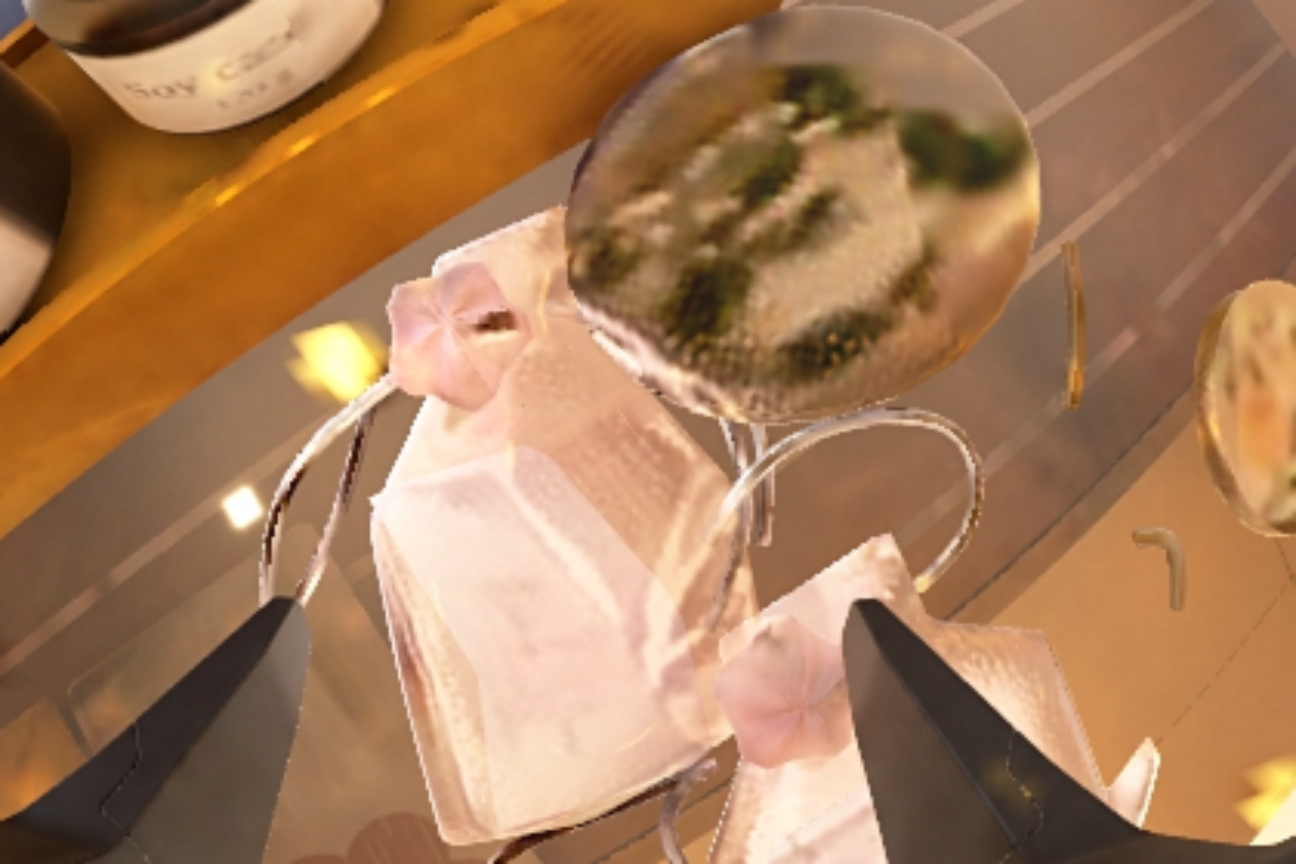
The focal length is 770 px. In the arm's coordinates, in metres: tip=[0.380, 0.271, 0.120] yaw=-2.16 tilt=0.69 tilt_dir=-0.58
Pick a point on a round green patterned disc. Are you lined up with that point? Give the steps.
Round green patterned disc: at (739, 236)
Where the gripper would land if lowered straight down: (577, 615)
Error right in the picture ≈ 0.031 m
Error up in the picture ≈ 0.071 m
Picture right, in the arm's axes = (cos(yaw), sin(yaw)) = (cos(-2.16), sin(-2.16)) = (-0.556, -0.831)
Picture up, in the arm's axes = (-sin(yaw), cos(yaw)) = (0.831, -0.556)
Move = error right × picture right + error up × picture up = 0.031 × (-0.556, -0.831) + 0.071 × (0.831, -0.556) = (0.042, -0.065) m
New position = tip + move = (0.380, 0.271) + (0.042, -0.065) = (0.422, 0.206) m
Length of the move = √(0.042² + (-0.065)²) = 0.077 m
Lined up (within 0.02 m)? 0.077 ≥ 0.02, so no
